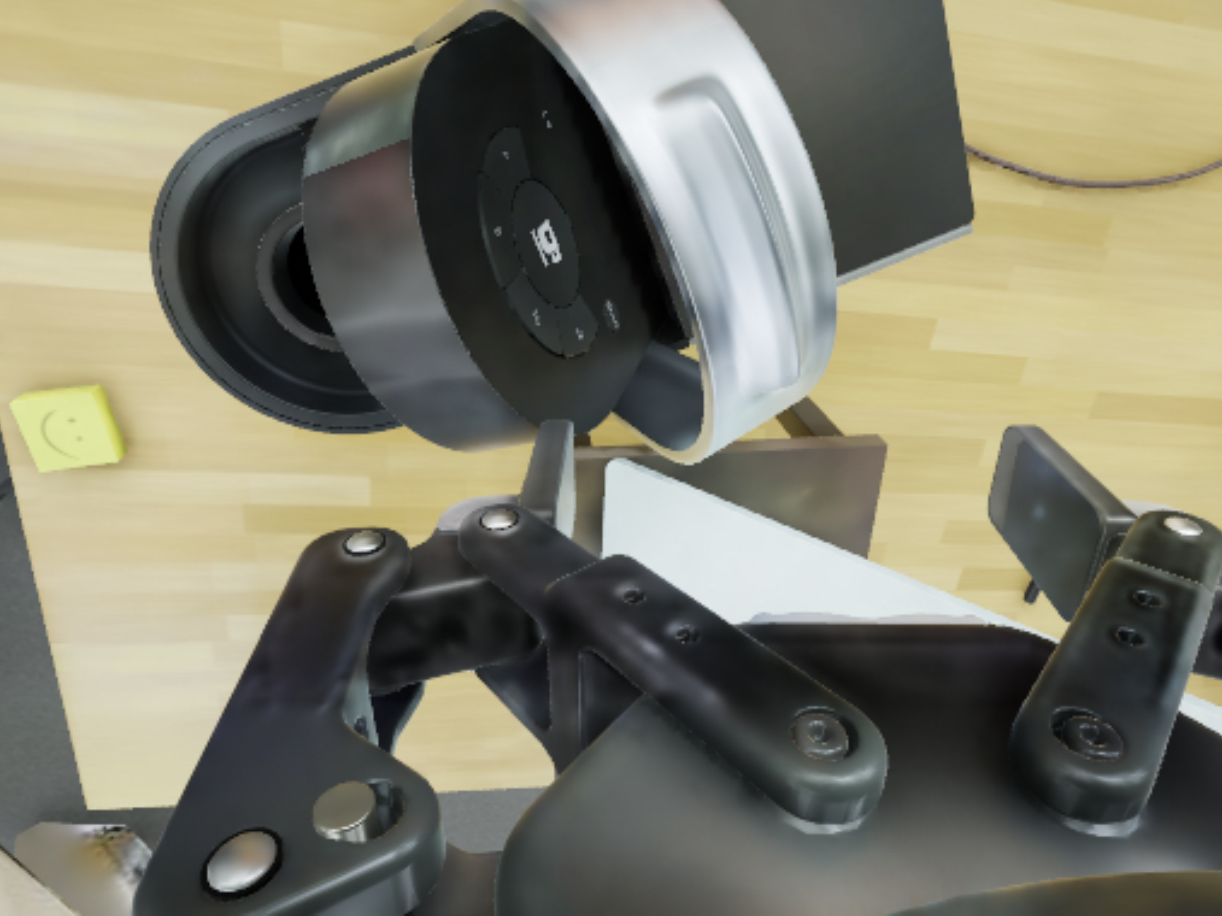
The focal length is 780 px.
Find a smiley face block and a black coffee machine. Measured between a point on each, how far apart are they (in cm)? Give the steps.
Smiley face block: pixel (68, 420), depth: about 52.9 cm
Black coffee machine: pixel (406, 179), depth: about 16.7 cm
Offset in the image plane: about 34.2 cm
Depth offset = 52.9 - 16.7 = 36.2 cm
Total distance = sqrt(offset in the image plane^2 + depth offset^2) = sqrt(34.2^2 + 36.2^2) = 49.8 cm
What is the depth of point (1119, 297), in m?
0.649
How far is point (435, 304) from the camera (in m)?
0.171
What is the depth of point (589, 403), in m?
0.225
